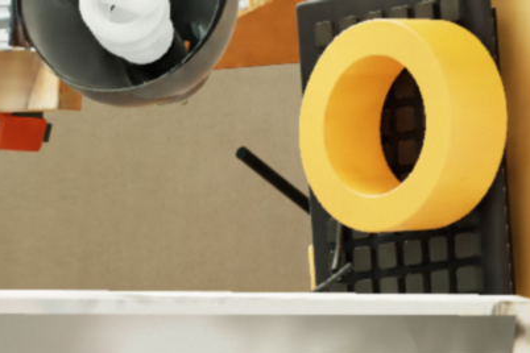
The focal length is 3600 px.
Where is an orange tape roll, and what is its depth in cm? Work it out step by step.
Location: (371, 61)
Opposite edges: (402, 20), (402, 230)
Span in pixels = 230 - 20 = 210 px
Physical span: about 11.6 cm
Distance from the camera = focal length * physical span / span in pixels = 3600 * 11.6 / 210 = 198.9 cm
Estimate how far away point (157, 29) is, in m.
2.124
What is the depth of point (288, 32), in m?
2.784
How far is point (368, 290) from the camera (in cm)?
205.6
